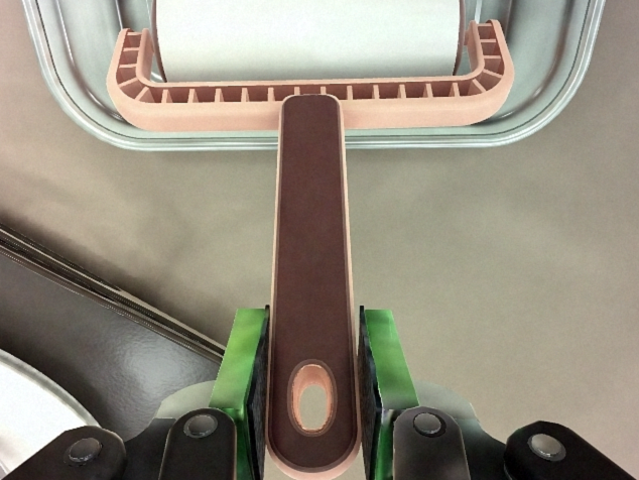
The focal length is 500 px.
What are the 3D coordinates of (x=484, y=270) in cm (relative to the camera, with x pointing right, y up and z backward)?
(9.3, -1.7, -28.0)

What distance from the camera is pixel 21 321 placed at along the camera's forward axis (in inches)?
11.02

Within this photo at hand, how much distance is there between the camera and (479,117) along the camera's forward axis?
0.536 ft

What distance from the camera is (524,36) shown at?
20.4 centimetres

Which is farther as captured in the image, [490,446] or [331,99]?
[331,99]

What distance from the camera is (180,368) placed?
0.300 meters

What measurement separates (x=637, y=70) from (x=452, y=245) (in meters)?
0.117

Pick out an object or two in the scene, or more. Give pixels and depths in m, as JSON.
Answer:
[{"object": "lint roller", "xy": [283, 68], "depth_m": 0.169}, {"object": "dark brown serving tray", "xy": [33, 252], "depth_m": 0.225}]

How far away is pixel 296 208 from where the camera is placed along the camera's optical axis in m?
0.136

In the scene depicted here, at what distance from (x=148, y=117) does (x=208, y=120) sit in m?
0.019

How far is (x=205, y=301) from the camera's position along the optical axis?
290mm

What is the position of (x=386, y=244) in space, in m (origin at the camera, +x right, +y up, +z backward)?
(0.037, -0.002, -0.271)

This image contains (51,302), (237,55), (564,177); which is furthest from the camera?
(51,302)

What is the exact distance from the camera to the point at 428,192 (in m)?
0.256

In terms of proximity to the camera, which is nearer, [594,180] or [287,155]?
[287,155]

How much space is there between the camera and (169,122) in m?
0.162

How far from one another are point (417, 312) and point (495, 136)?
0.456 feet

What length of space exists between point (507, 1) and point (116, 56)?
0.518 ft
